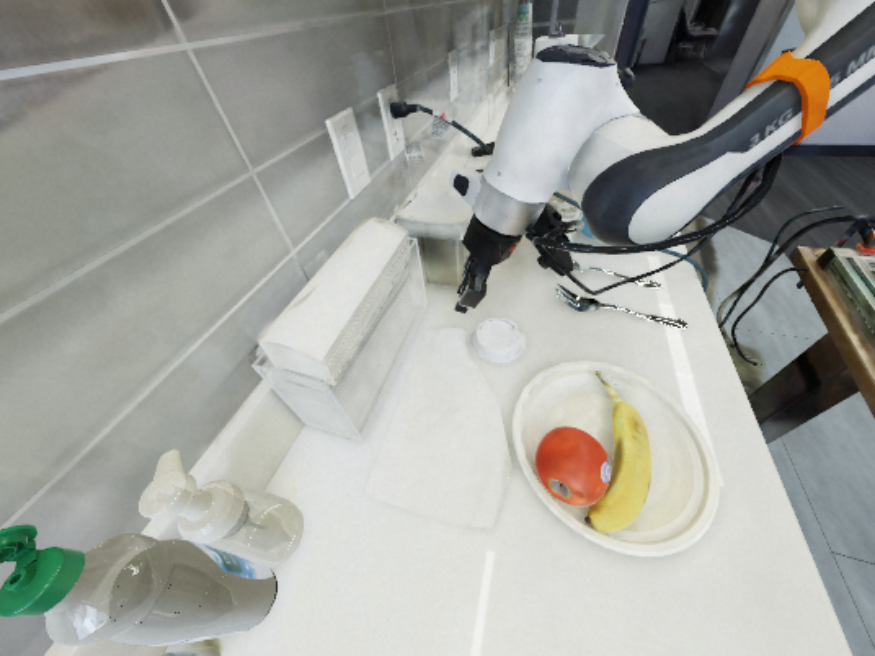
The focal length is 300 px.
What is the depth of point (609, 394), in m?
0.414
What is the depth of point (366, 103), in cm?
49.9
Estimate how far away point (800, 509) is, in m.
0.999
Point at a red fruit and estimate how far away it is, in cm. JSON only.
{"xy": [568, 475], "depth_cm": 30.7}
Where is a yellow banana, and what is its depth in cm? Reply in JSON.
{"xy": [632, 459], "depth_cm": 34.0}
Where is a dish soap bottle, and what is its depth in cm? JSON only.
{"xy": [139, 589], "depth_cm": 19.2}
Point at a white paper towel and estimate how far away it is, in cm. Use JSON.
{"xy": [439, 405], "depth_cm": 44.3}
